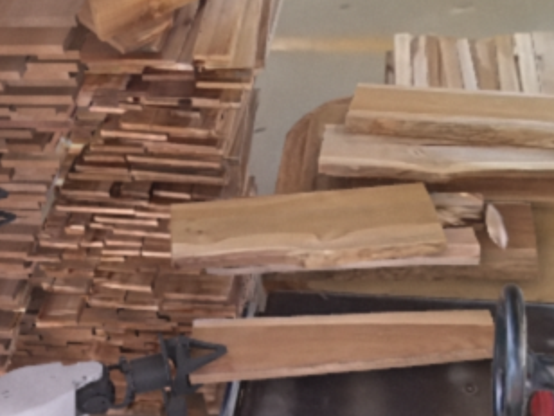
depth check: the brown plank @ (367,350) vs the black handwheel @ (518,368), which is farther the brown plank
The brown plank @ (367,350) from the black handwheel @ (518,368), distance? Round it. about 37 centimeters
distance from camera to the spot at (277,289)? Round it. about 165 centimeters
